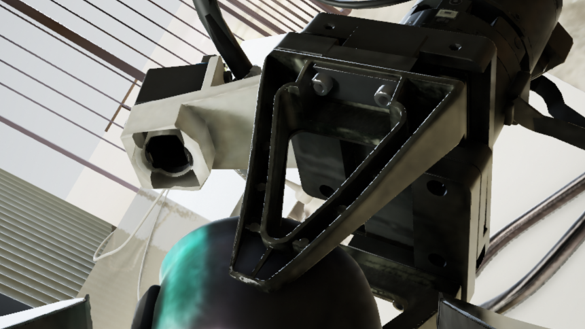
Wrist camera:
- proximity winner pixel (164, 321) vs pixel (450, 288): pixel (164, 321)
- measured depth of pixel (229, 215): 844mm
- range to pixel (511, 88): 254mm
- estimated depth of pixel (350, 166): 245mm
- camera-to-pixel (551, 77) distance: 518mm
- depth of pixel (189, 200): 1060mm
